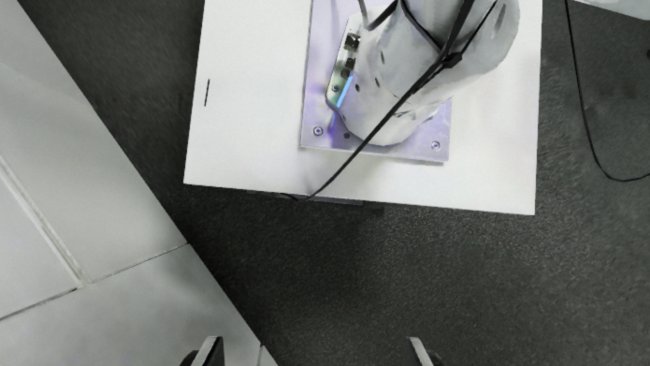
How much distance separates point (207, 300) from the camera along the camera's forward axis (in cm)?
84.7

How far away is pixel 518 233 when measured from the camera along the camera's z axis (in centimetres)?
132.8

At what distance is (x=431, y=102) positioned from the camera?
0.32 m

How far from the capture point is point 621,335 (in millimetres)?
1363

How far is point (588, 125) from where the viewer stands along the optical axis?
4.669ft

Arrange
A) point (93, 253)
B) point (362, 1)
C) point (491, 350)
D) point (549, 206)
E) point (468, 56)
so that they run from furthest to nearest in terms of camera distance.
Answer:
point (549, 206) > point (491, 350) > point (93, 253) > point (362, 1) > point (468, 56)

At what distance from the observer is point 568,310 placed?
1.33 m

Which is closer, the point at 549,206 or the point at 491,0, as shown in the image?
the point at 491,0

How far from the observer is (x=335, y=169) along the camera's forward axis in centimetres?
46.4

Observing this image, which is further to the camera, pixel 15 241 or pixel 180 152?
pixel 180 152

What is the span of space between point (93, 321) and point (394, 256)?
1049 millimetres

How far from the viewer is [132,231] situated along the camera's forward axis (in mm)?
717

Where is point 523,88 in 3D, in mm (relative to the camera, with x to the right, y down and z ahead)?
(360, -172, 523)

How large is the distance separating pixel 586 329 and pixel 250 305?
155.7 centimetres

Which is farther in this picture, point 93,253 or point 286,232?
point 286,232

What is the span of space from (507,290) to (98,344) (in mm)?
1492

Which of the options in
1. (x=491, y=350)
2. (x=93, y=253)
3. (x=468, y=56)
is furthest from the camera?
(x=491, y=350)

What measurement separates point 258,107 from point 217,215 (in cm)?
81.1

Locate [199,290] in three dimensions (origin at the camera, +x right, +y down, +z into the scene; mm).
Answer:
(-384, 329, 842)

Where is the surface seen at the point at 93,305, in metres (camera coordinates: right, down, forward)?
(-0.394, 0.209, 0.464)

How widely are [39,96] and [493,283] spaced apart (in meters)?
1.76

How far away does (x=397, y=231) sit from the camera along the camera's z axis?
4.091 feet

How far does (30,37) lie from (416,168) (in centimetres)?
127.5
